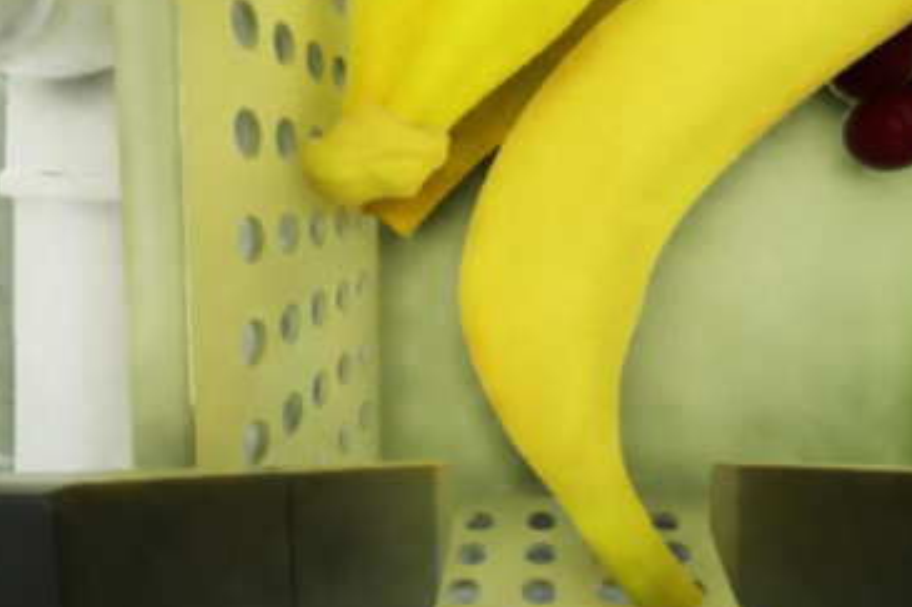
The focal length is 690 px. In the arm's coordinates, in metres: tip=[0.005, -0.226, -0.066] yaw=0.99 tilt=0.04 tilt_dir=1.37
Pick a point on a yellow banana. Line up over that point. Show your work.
Yellow banana: at (528, 246)
Spot straight below the gripper: (568, 438)
Offset right in the picture ≈ -0.007 m
Offset up in the picture ≈ 0.034 m
Picture right, in the arm's axes = (cos(yaw), sin(yaw)) = (cos(0.99), sin(0.99)) = (0.549, 0.836)
Picture up, in the arm's axes = (-sin(yaw), cos(yaw)) = (-0.836, 0.549)
Move = offset right × picture right + offset up × picture up = -0.007 × (0.549, 0.836) + 0.034 × (-0.836, 0.549) = (-0.032, 0.013) m
Target = tip + move = (0.005, -0.226) + (-0.032, 0.013) = (-0.027, -0.213) m
Distance to move = √((-0.032)² + 0.013²) = 0.035 m
Lined up to begin with (within 0.02 m)? 0.035 ≥ 0.02, so no
